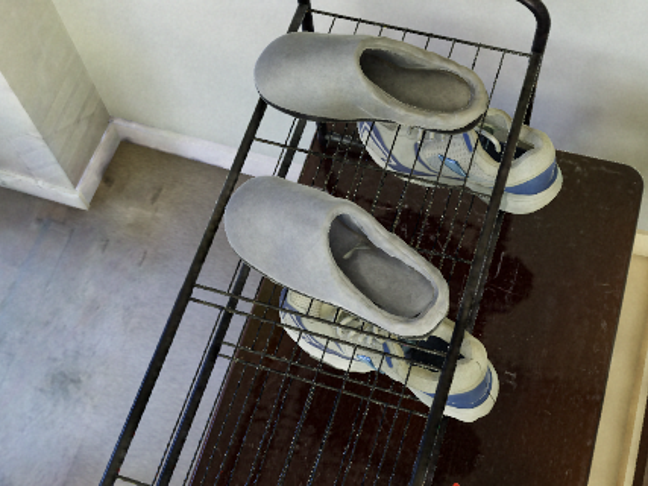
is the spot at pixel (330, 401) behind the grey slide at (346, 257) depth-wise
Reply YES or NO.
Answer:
YES
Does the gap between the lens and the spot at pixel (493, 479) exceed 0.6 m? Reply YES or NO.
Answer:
YES
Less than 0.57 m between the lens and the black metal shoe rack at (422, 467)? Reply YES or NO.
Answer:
NO
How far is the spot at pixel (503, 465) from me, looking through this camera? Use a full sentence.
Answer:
The camera is separated from the spot at pixel (503, 465) by 1.23 m.
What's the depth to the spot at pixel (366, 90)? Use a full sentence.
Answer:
The spot at pixel (366, 90) lies at roughly 1.02 m from the camera.
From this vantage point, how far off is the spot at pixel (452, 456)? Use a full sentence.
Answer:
Looking through the camera, the spot at pixel (452, 456) is about 1.24 m away.
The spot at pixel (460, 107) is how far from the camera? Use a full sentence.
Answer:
Seen from the camera, the spot at pixel (460, 107) lies at a depth of 1.05 m.
